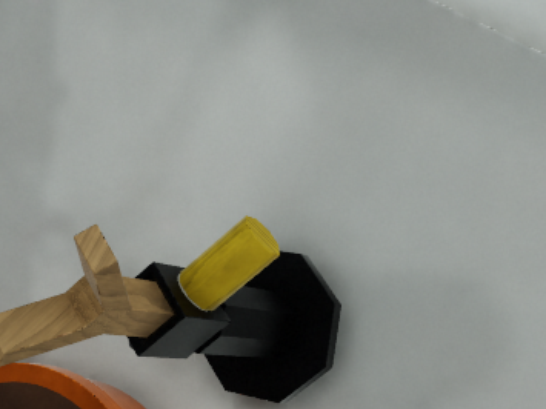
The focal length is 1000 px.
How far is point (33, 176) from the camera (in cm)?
43.4
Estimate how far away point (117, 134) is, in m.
0.412
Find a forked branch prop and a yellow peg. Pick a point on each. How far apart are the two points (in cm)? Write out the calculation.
Forked branch prop: at (33, 325), depth ≈ 26.4 cm
Yellow peg: at (259, 248), depth ≈ 28.6 cm
Gap across the image ≈ 6.5 cm
Depth gap = 28.6 − 26.4 = 2.2 cm
Total distance = √(gap across the image² + depth gap²) = √(6.5² + 2.2²) = 6.9 cm
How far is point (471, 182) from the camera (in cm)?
32.6
